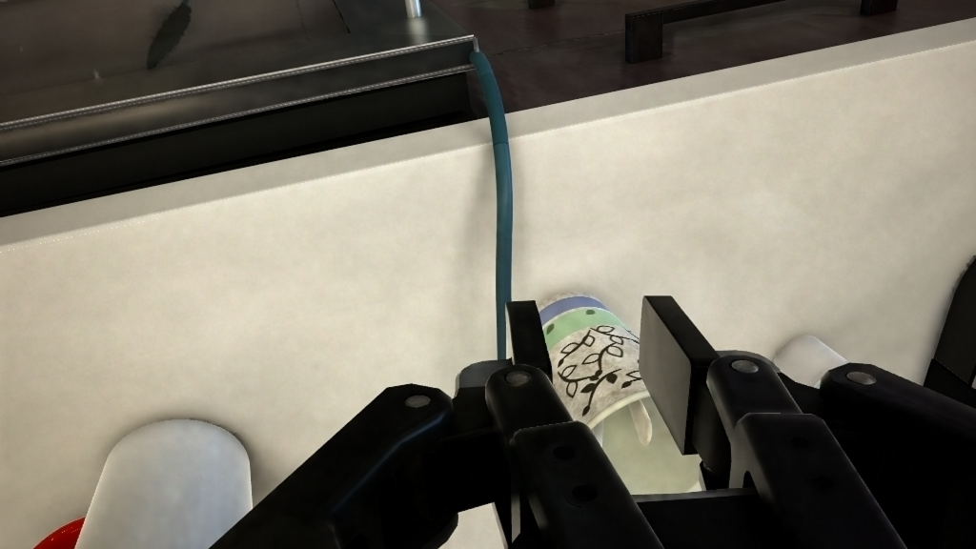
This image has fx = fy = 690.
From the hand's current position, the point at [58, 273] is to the left.
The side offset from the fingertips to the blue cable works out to 0.6 cm left.
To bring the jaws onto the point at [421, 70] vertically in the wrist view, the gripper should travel 4.8 cm up.
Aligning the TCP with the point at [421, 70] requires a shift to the left.
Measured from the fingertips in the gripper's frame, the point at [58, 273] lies 22.2 cm left, 4.0 cm down and 16.6 cm forward.
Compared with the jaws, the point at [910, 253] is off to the right.
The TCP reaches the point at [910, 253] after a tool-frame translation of 28.5 cm right, 7.8 cm down and 28.8 cm forward.
